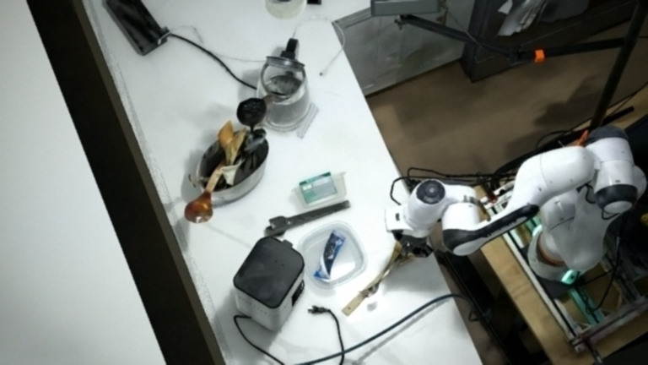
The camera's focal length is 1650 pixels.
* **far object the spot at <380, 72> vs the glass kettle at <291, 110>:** The spot at <380, 72>.
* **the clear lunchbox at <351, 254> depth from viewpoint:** 4.48 m.
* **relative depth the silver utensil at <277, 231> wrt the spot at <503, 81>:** -1.13 m.
